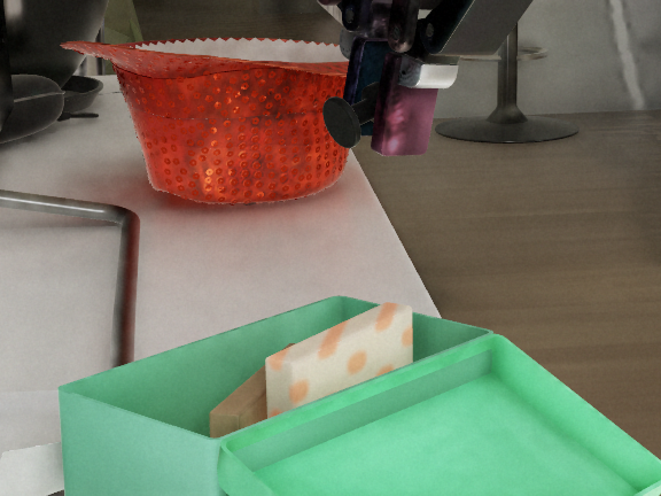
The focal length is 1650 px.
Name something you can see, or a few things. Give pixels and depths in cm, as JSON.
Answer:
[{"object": "red hat", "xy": [262, 142], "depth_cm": 106.6}, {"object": "black knob", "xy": [336, 116], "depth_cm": 60.2}]

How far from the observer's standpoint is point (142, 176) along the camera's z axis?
1189mm

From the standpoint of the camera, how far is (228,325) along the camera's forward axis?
836mm

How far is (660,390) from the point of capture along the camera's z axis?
99.53 inches

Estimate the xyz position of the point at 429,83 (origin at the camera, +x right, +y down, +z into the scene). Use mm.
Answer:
(35, -59, 589)

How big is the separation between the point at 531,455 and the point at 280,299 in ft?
1.085

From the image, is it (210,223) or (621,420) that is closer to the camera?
(210,223)

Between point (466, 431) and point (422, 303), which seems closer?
point (466, 431)

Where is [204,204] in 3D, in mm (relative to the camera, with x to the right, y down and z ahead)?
(-84, -29, 1098)

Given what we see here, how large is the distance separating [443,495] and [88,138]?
85.2 cm

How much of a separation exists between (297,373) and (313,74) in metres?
0.494

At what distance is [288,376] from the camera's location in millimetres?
548

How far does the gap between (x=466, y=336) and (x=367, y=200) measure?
499mm

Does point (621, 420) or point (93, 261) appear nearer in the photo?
point (93, 261)

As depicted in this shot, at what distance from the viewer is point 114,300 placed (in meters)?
0.883

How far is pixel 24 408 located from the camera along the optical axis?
653 mm

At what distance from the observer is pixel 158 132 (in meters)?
1.058

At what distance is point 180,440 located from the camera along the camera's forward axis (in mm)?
507
